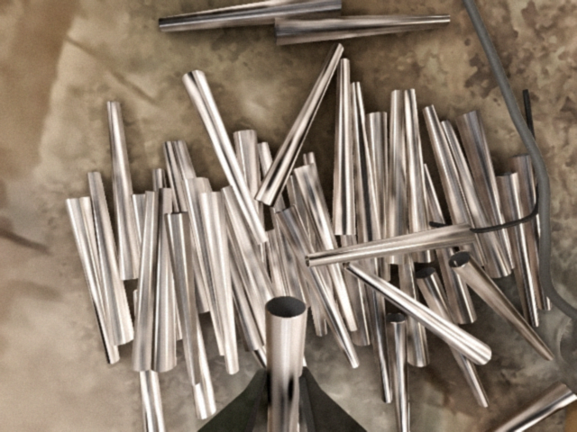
The picture puts the steel tube at pixel <303, 26> at a depth of 25.8 cm.
The fingertips will meet the shiny tube at pixel <471, 120> after a gripper-frame move of 16.7 cm to the right, 19.1 cm up and 9.1 cm forward.
To bring the tool in line with the steel tube at pixel <303, 26>, nudge it right.
In the tool frame, the up-or-down offset from the tool line to the steel tube at pixel <303, 26> is 26.5 cm up.
